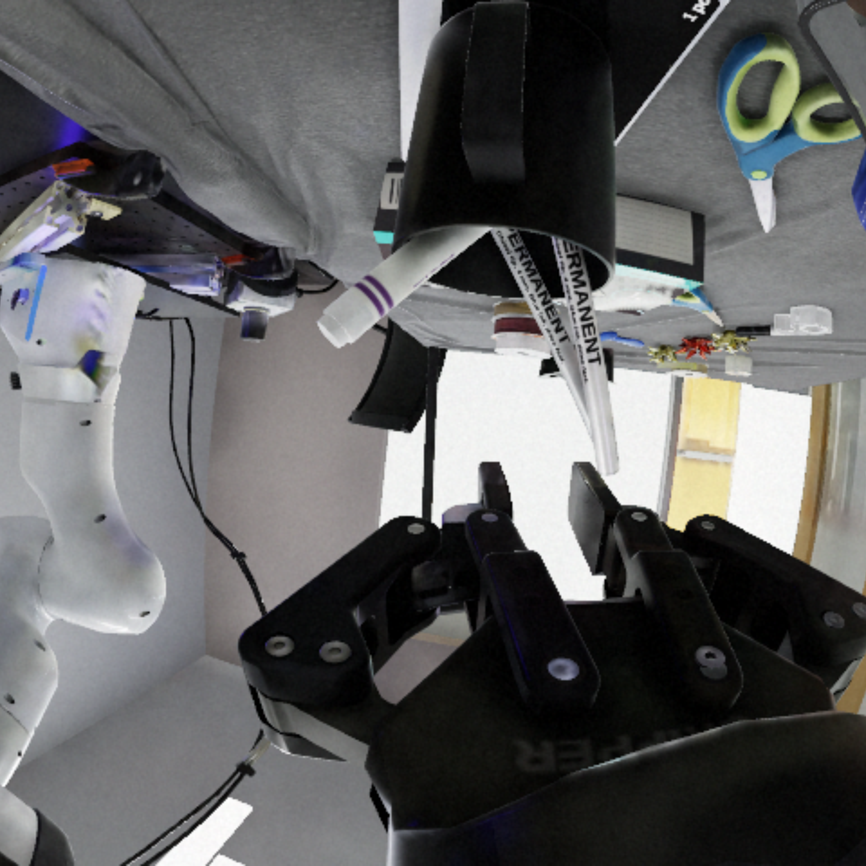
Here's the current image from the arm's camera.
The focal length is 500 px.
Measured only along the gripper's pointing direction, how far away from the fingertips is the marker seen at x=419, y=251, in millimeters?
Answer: 21
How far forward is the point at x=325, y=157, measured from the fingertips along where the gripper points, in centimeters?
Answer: 21.1
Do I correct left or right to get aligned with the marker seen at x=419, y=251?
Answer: left
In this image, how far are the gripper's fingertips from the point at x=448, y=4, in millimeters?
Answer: 190
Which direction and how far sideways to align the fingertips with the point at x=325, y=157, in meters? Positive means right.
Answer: -0.118
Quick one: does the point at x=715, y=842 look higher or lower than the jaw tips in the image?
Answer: lower
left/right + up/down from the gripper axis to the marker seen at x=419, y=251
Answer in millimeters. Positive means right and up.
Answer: [-40, 78]
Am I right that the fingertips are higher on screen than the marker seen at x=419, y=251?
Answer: no
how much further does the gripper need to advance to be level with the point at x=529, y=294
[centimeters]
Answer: 5.5
